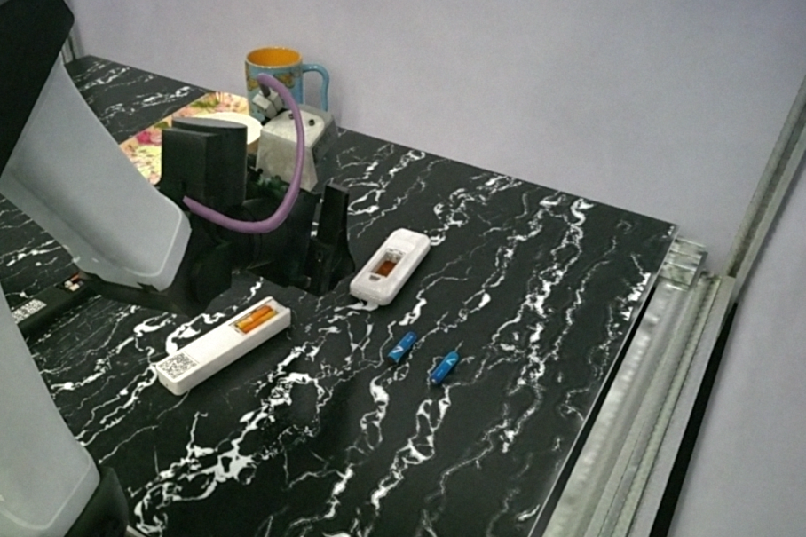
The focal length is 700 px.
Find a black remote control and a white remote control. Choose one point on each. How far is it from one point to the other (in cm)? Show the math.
Black remote control: at (41, 310), depth ≈ 74.8 cm
White remote control: at (183, 374), depth ≈ 66.8 cm
Difference in the image plane ≈ 18.1 cm
Depth difference = 74.8 − 66.8 = 8.0 cm
Straight-line distance = √(difference in the image plane² + depth difference²) = √(18.1² + 8.0²) = 19.8 cm
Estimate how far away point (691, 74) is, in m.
0.84
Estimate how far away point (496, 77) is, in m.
0.96
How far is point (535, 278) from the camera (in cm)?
82.3
